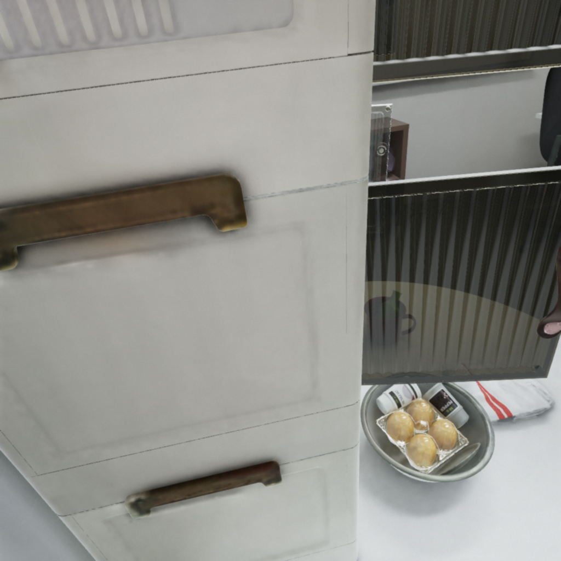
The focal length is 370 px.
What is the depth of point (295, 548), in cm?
45.2
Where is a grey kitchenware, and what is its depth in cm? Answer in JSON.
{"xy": [465, 457], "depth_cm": 57.4}
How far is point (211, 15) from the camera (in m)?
0.163
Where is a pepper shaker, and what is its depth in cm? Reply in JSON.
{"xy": [446, 402], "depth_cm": 61.0}
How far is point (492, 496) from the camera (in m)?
0.558
